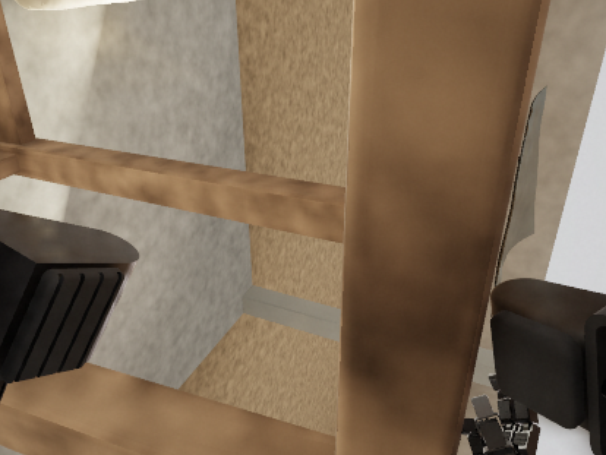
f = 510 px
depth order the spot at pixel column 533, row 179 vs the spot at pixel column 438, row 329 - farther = The spot at pixel column 533, row 179.
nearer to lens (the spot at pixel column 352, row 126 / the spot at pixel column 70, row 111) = The spot at pixel column 352, row 126.
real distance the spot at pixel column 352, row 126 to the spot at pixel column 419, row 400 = 6cm.
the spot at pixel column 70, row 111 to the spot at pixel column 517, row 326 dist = 192cm.
